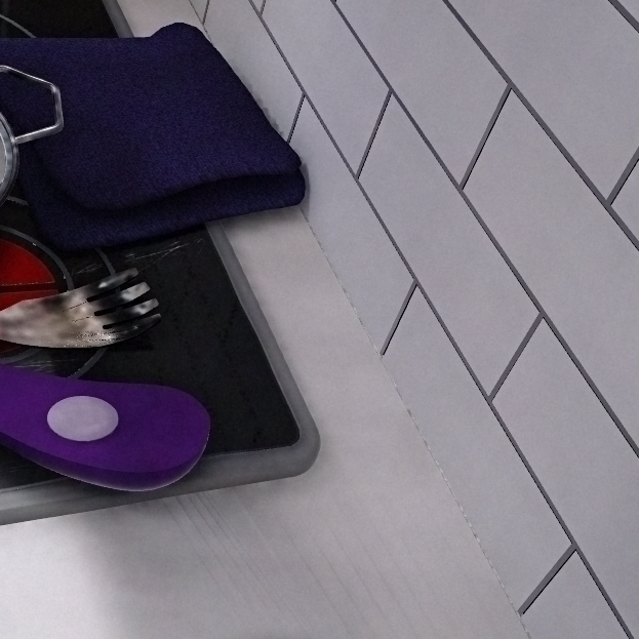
3D dist the purple toy eggplant @ <130, 434> to the surface at <428, 63>	0.140 m.
more distant: the purple toy eggplant @ <130, 434> or the dark blue folded cloth @ <133, 155>	The dark blue folded cloth.
proximity winner the surface at <268, 569> vs the surface at <171, 323>	The surface at <268, 569>.
